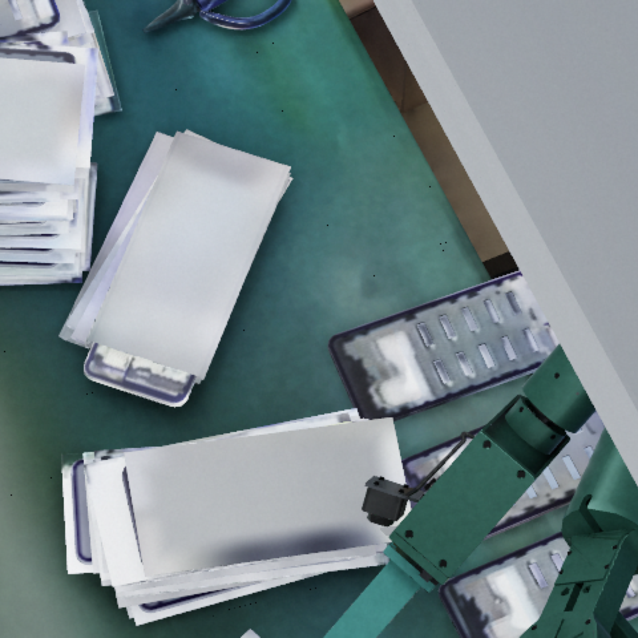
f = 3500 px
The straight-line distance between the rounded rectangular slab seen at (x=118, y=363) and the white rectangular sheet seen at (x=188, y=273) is 0.3 ft.
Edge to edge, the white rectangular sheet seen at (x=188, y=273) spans 0.3 ft.
